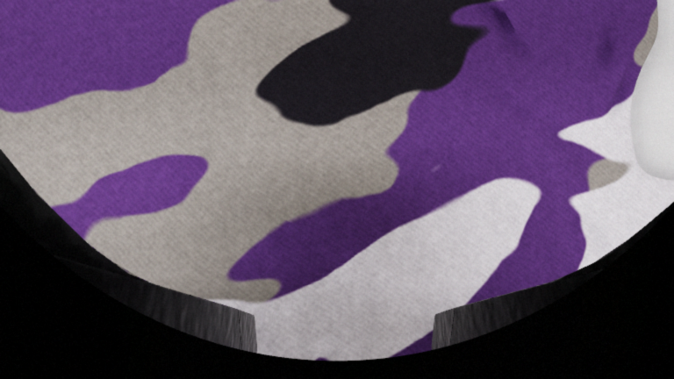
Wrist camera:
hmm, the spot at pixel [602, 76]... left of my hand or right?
Right.
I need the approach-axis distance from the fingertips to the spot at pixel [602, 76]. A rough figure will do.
9 cm.
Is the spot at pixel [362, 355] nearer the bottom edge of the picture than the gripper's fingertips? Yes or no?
Yes.
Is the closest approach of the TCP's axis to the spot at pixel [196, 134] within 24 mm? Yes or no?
No.
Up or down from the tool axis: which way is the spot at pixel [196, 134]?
Up.
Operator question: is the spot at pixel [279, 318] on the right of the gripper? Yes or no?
No.
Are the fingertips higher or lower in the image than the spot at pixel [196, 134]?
Lower.
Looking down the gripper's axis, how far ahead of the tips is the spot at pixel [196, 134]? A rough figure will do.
4 cm.
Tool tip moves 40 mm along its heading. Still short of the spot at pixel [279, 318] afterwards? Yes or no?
No.
